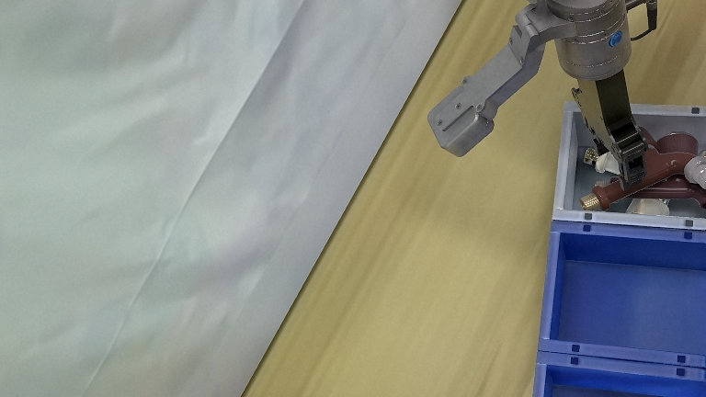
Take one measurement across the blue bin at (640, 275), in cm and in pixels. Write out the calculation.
Actual size ≈ 12.3 cm
Edges: (621, 359), (635, 226)
Apparent size = √((635 − 621)² + (359 − 226)²) = 134 px
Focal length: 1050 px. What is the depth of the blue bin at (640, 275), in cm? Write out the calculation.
Distance from the camera = focal length × actual size ÷ apparent size = 1050 × 12.3 ÷ 134 = 96.4 cm
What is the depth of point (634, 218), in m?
0.947
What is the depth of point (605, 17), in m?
0.763
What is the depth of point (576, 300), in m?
1.007
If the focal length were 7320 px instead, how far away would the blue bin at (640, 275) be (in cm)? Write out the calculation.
Distance from the camera = focal length × actual size ÷ apparent size = 7320 × 12.3 ÷ 134 = 671.9 cm
